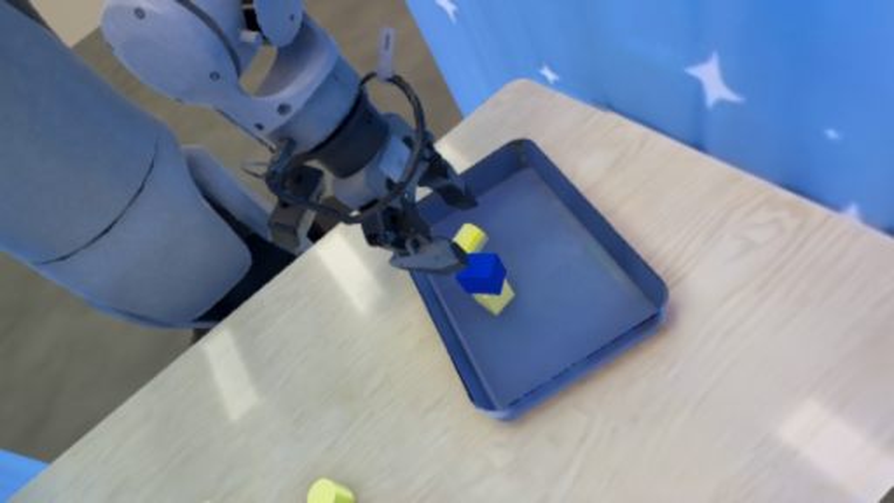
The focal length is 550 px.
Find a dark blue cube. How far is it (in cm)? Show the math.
Position in the image: (481, 266)
Endpoints: (481, 253), (481, 292)
Apparent size = 292 - 253 = 39 px
True size ≈ 3.7 cm
Depth = focal length · true size / apparent size = 550 · 3.7 / 39 = 52.2 cm
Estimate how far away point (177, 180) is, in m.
0.646
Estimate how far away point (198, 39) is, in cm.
28.6
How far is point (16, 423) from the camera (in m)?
1.987
